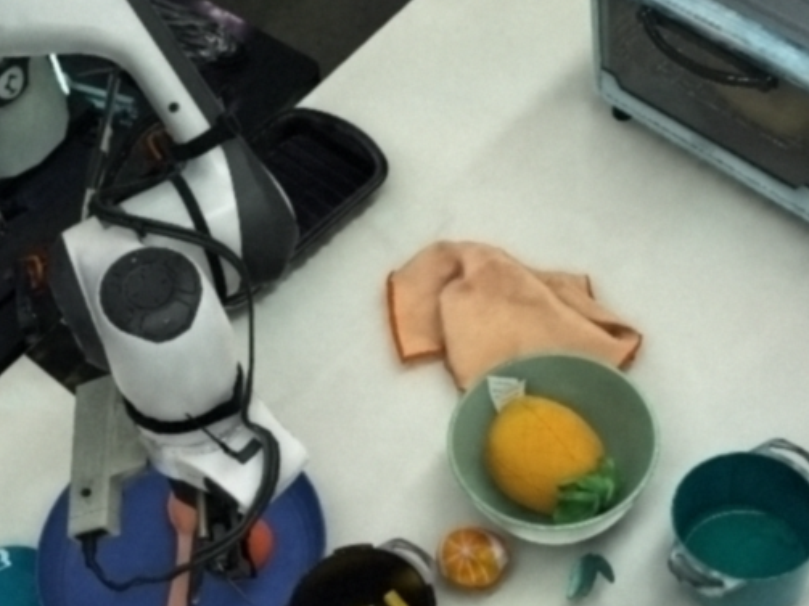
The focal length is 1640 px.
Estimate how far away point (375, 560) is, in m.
1.31
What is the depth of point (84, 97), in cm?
178.9
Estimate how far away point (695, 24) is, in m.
1.42
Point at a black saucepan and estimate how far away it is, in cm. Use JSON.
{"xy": [362, 573], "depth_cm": 132.5}
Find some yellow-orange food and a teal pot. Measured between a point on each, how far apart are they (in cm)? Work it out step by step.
Yellow-orange food: at (549, 446), depth ≈ 132.3 cm
Teal pot: at (719, 515), depth ≈ 134.4 cm
Difference in the image plane ≈ 15.5 cm
Depth difference = 134.4 - 132.3 = 2.1 cm
Straight-line distance = sqrt(difference in the image plane^2 + depth difference^2) = sqrt(15.5^2 + 2.1^2) = 15.6 cm
